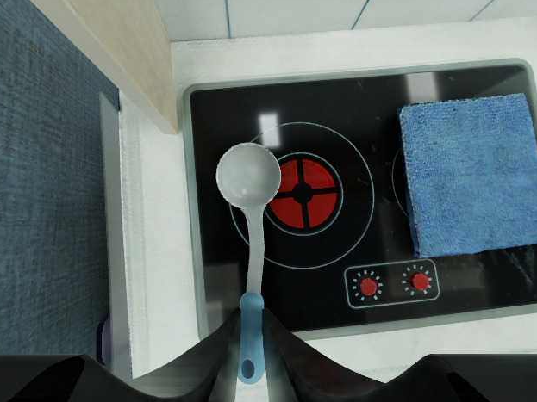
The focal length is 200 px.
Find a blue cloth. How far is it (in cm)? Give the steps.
Position in the image: (489, 192)
Endpoints: (466, 99), (484, 250)
Apparent size = √((484 − 466)² + (250 − 99)²) = 152 px
True size ≈ 10.9 cm
Depth = focal length × true size ÷ apparent size = 200 × 10.9 ÷ 152 = 14.3 cm
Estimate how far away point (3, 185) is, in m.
0.142
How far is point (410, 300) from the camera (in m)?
0.142
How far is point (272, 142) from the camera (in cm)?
14.8
